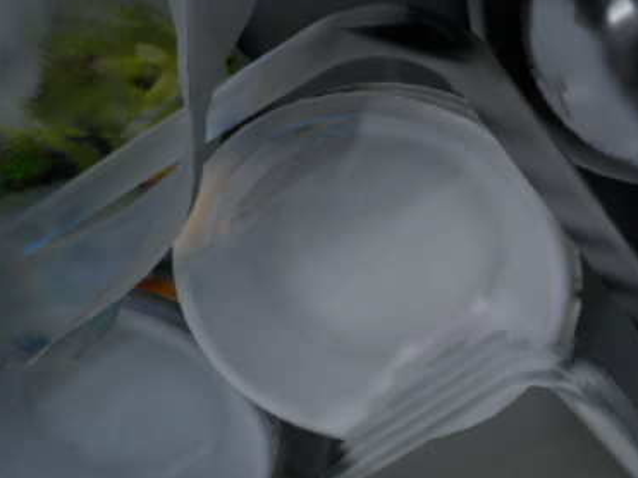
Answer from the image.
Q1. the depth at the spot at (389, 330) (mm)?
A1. 205 mm.

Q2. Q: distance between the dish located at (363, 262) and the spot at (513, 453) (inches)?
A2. 2.0 in.

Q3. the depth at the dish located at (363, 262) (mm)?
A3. 199 mm.

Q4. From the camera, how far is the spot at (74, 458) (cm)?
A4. 23.9 cm.

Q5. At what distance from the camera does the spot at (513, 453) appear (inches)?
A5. 8.0 in.

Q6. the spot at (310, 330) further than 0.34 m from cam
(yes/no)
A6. No.

